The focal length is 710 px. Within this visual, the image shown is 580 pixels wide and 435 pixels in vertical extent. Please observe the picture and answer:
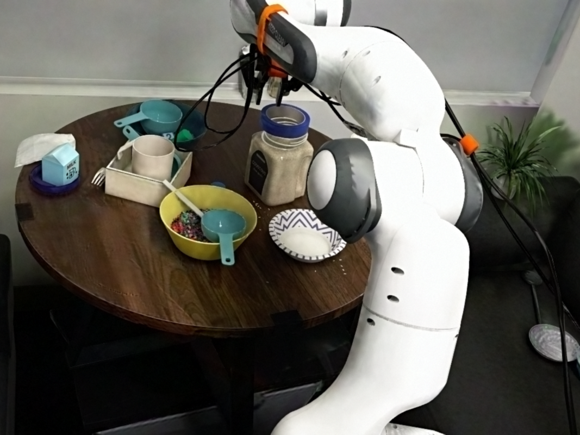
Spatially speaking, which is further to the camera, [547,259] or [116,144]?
[116,144]

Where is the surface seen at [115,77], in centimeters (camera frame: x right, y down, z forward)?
(-52.5, -42.1, 213.4)

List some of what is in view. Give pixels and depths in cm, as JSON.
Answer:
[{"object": "blue ring", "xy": [281, 111], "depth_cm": 143.6}, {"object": "small plant", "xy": [512, 185], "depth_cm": 230.8}, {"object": "open jar", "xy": [285, 166], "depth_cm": 138.9}, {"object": "light blue box", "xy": [54, 162], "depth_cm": 134.3}, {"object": "teal measuring cup", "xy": [155, 116], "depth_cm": 158.1}]

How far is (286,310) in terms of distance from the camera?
1.213 meters

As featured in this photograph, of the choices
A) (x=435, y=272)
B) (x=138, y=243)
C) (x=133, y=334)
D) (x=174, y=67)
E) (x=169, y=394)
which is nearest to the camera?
(x=435, y=272)

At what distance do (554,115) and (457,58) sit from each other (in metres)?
0.469

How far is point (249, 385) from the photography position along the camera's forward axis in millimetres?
1460

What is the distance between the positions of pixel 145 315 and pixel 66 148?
410mm

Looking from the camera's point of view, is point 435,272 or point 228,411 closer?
point 435,272

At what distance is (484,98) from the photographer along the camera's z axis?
253.3cm

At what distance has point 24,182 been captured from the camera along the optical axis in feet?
4.498

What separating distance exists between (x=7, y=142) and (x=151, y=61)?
0.489m

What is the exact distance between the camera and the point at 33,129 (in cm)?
210.2

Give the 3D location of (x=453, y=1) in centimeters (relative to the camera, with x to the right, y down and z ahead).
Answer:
(52.0, -68.7, 227.5)

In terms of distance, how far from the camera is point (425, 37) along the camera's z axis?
2330 millimetres

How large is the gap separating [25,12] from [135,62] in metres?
0.331

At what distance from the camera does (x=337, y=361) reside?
1.712m

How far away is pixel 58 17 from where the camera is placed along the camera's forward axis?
6.486ft
